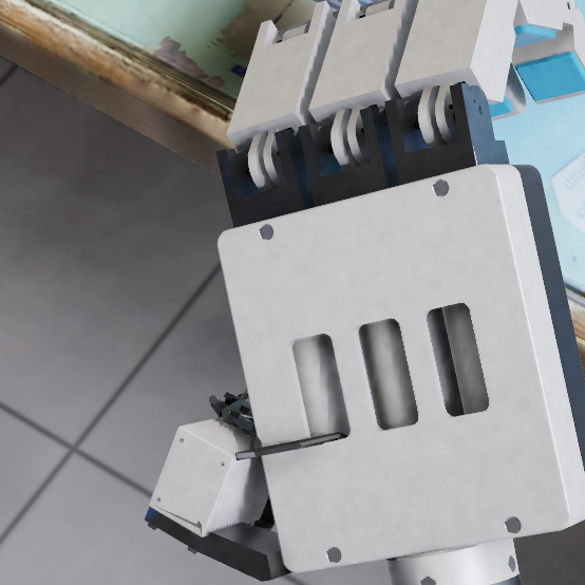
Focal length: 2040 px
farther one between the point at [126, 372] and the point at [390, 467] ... The point at [126, 372].
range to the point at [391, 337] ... 0.64 m.
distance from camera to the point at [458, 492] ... 0.63 m.
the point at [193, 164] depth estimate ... 1.87 m.
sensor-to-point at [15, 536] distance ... 1.69 m.
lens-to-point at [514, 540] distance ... 1.65 m.
